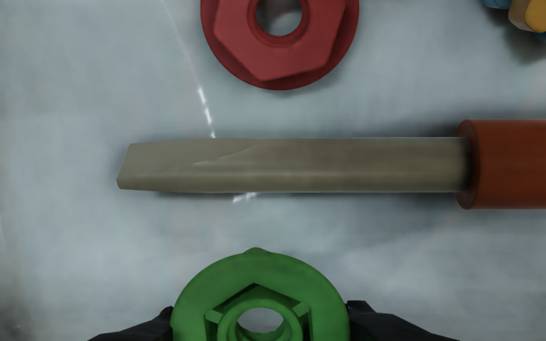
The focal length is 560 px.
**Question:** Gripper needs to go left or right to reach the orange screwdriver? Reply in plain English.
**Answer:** It's right for the orange screwdriver.

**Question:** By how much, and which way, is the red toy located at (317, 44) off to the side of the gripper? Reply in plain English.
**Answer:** It comes to 0.011 m to the right.

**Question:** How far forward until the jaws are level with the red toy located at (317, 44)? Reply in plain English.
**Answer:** Close to 0.012 m.

